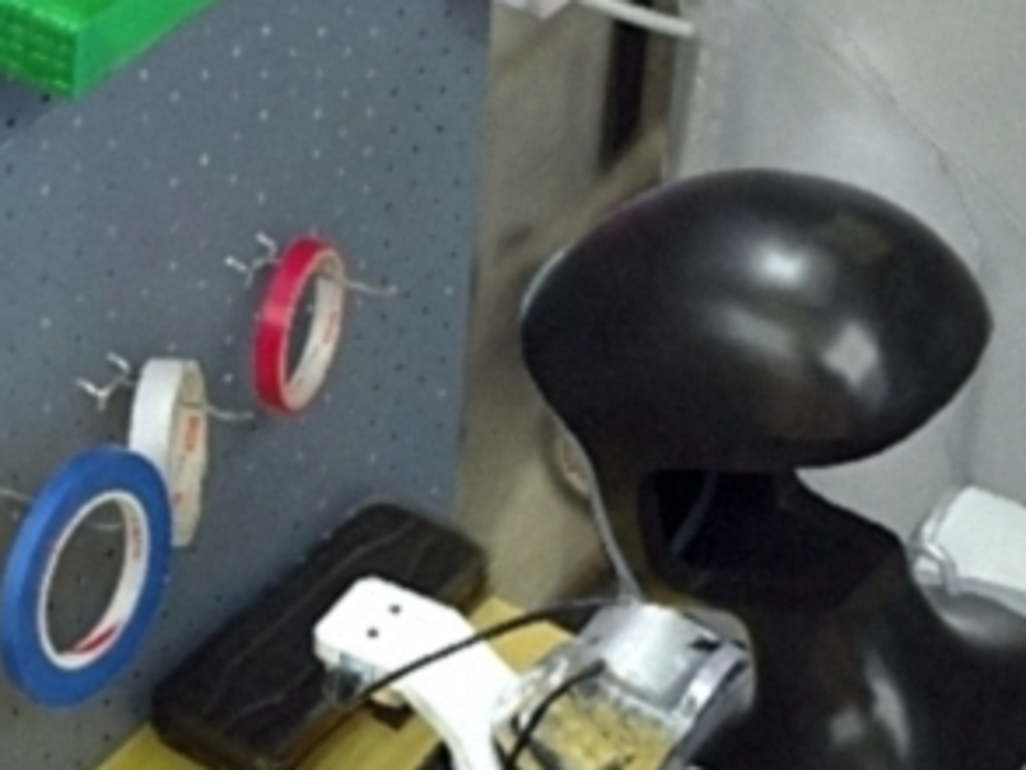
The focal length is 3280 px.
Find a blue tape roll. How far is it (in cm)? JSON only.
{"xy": [106, 474], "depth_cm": 148.4}
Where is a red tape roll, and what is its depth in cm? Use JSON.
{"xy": [267, 348], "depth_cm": 163.4}
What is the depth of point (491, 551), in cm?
183.9
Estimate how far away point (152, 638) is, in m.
1.730
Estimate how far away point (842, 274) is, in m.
0.978
